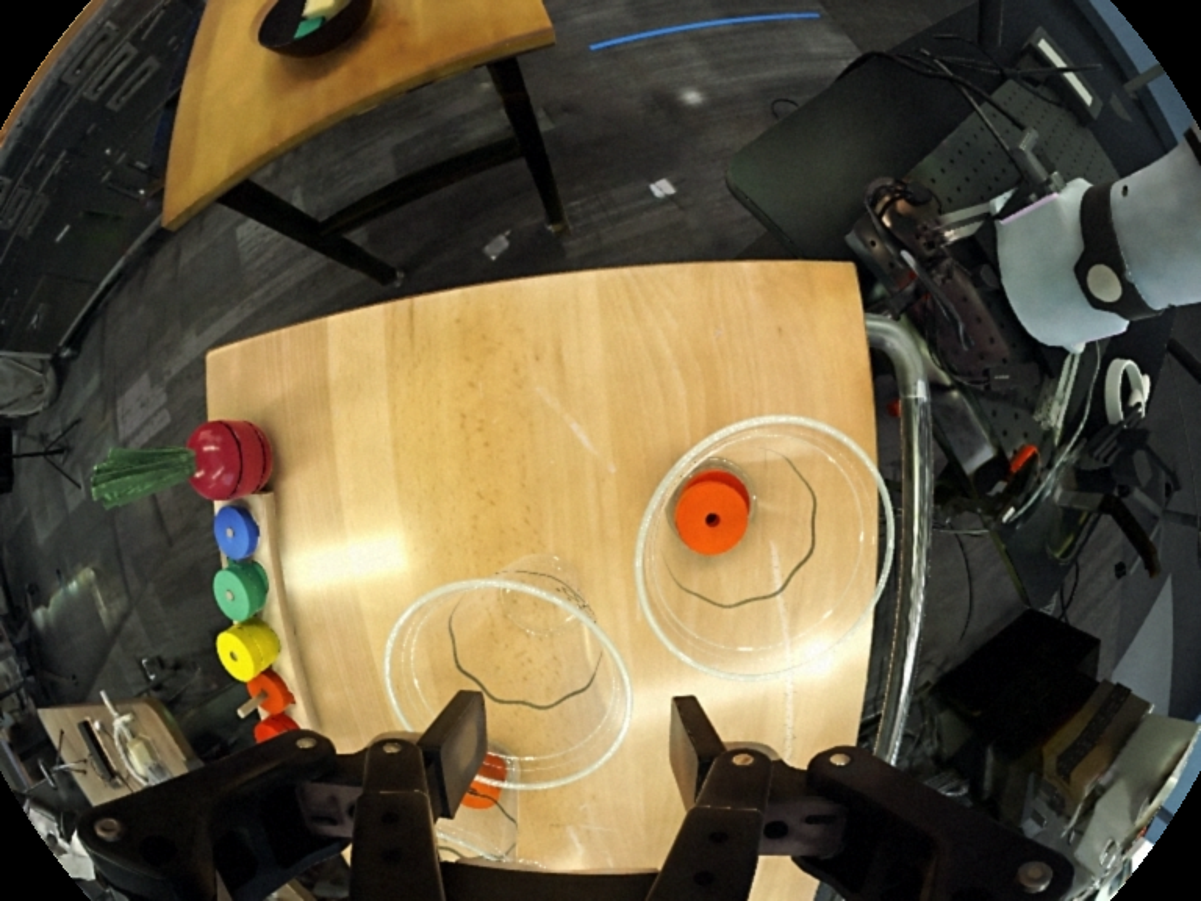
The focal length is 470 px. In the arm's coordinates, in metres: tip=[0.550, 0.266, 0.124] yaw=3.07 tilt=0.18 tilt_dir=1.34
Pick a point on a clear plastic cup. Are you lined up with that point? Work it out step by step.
Clear plastic cup: at (570, 723)
Going straight down, the gripper lands at: (591, 603)
Offset right in the picture: about -0.008 m
Offset up in the picture: about -0.044 m
Picture right, in the arm's axes = (cos(yaw), sin(yaw)) = (cos(3.07), sin(3.07)) = (-0.997, 0.072)
Picture up, in the arm's axes = (-sin(yaw), cos(yaw)) = (-0.072, -0.997)
Move = offset right * picture right + offset up * picture up = -0.008 * (-0.997, 0.072) + (-0.044) * (-0.072, -0.997) = (0.011, 0.043) m
Goal = tip + move = (0.550, 0.266) + (0.011, 0.043) = (0.561, 0.309) m
Length of the move = sqrt(0.011^2 + 0.043^2) = 0.044 m
Lined up (within 0.02 m)? 0.044 >= 0.02, so no
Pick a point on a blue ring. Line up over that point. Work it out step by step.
Blue ring: at (233, 520)
Going straight down, the gripper lands at: (591, 603)
Offset right in the picture: about -0.236 m
Offset up in the picture: about 0.026 m
Picture right, in the arm's axes = (cos(yaw), sin(yaw)) = (cos(3.07), sin(3.07)) = (-0.997, 0.072)
Picture up, in the arm's axes = (-sin(yaw), cos(yaw)) = (-0.072, -0.997)
Move = offset right * picture right + offset up * picture up = -0.236 * (-0.997, 0.072) + 0.026 * (-0.072, -0.997) = (0.233, -0.043) m
Goal = tip + move = (0.550, 0.266) + (0.233, -0.043) = (0.783, 0.223) m
Length of the move = sqrt(0.233^2 + (-0.043)^2) = 0.237 m
Lined up before moving (within 0.02 m)? 0.237 >= 0.02, so no
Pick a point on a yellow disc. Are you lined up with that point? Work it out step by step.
Yellow disc: at (243, 648)
Going straight down, the gripper lands at: (591, 603)
Offset right in the picture: about -0.228 m
Offset up in the picture: about -0.055 m
Picture right, in the arm's axes = (cos(yaw), sin(yaw)) = (cos(3.07), sin(3.07)) = (-0.997, 0.072)
Picture up, in the arm's axes = (-sin(yaw), cos(yaw)) = (-0.072, -0.997)
Move = offset right * picture right + offset up * picture up = -0.228 * (-0.997, 0.072) + (-0.055) * (-0.072, -0.997) = (0.231, 0.038) m
Goal = tip + move = (0.550, 0.266) + (0.231, 0.038) = (0.781, 0.304) m
Length of the move = sqrt(0.231^2 + 0.038^2) = 0.234 m
Lined up (within 0.02 m)? 0.234 >= 0.02, so no
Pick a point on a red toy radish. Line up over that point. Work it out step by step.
Red toy radish: at (243, 435)
Going straight down, the gripper lands at: (591, 603)
Offset right in the picture: about -0.211 m
Offset up in the picture: about 0.081 m
Picture right, in the arm's axes = (cos(yaw), sin(yaw)) = (cos(3.07), sin(3.07)) = (-0.997, 0.072)
Picture up, in the arm's axes = (-sin(yaw), cos(yaw)) = (-0.072, -0.997)
Move = offset right * picture right + offset up * picture up = -0.211 * (-0.997, 0.072) + 0.081 * (-0.072, -0.997) = (0.205, -0.096) m
Goal = tip + move = (0.550, 0.266) + (0.205, -0.096) = (0.755, 0.170) m
Length of the move = sqrt(0.205^2 + (-0.096)^2) = 0.226 m
Lined up before moving (within 0.02 m)? 0.226 >= 0.02, so no
